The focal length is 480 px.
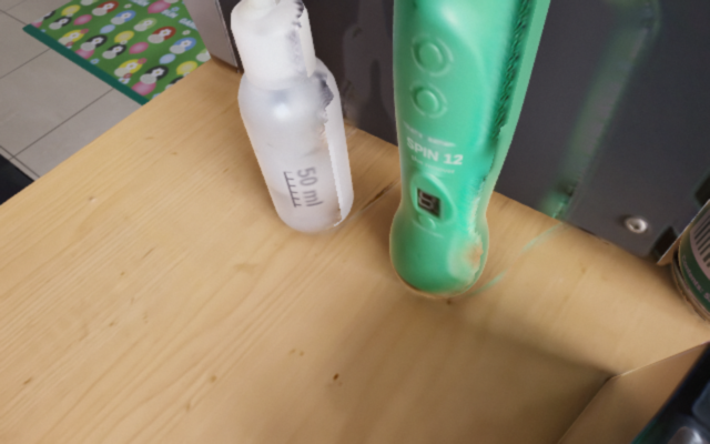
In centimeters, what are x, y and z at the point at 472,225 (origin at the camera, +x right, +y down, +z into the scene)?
(3.7, 0.1, 15.3)

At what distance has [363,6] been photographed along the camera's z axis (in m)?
0.179

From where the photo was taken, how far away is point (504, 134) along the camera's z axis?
0.120 meters

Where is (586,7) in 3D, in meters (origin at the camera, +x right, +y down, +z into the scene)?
(0.064, -0.059, 0.132)

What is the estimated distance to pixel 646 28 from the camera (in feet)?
0.413

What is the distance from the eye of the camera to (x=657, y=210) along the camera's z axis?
0.528 feet

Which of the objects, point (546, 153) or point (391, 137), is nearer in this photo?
point (546, 153)

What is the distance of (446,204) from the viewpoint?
14.0 centimetres

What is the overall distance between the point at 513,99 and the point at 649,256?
0.105 metres

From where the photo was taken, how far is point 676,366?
0.115m

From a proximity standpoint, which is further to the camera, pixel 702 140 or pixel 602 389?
pixel 602 389

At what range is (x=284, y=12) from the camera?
5.40 inches

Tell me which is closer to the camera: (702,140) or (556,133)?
(702,140)

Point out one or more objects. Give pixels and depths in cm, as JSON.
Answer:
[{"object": "white needle bottle", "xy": [287, 118], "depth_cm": 15.5}]

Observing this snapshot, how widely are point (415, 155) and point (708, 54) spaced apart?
78mm

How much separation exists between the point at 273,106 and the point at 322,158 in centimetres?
2.8

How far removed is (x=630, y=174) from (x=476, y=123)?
3.04 inches

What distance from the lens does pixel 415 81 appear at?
11.0 centimetres
